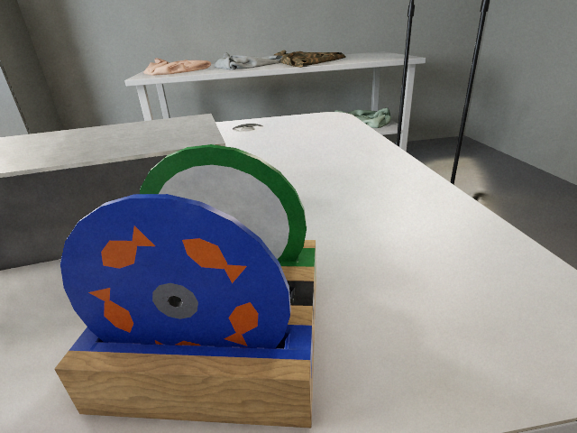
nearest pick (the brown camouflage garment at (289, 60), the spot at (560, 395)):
the spot at (560, 395)
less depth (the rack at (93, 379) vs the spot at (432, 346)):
the rack at (93, 379)
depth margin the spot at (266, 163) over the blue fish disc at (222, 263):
52 mm
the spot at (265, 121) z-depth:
820 mm
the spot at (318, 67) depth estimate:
1856 mm
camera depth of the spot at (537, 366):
216 mm
